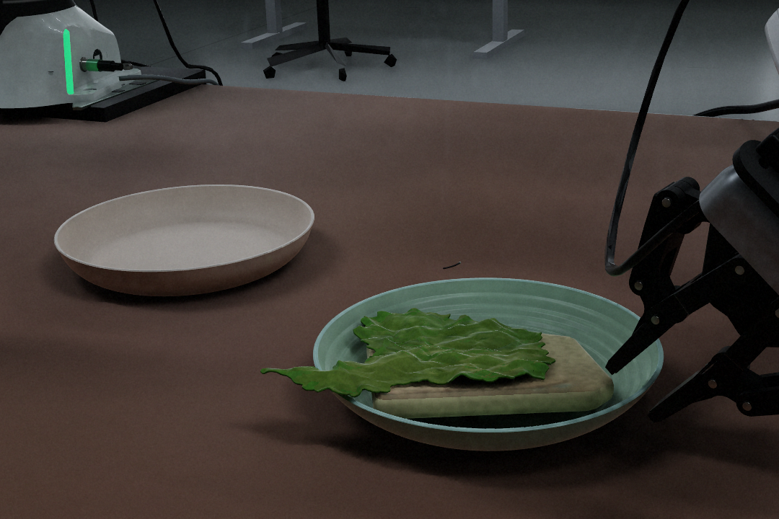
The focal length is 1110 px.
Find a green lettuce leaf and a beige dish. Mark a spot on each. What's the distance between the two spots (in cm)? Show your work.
Green lettuce leaf: at (493, 355), depth ~ 61.5 cm
Beige dish: at (159, 223), depth ~ 93.6 cm
Offset in the image plane ~ 26.3 cm
Depth offset = 93.6 - 61.5 = 32.1 cm
Straight-line distance = sqrt(offset in the image plane**2 + depth offset**2) = sqrt(26.3**2 + 32.1**2) = 41.5 cm
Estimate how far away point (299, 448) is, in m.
0.598
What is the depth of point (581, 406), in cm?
58.1
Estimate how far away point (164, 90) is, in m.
1.404
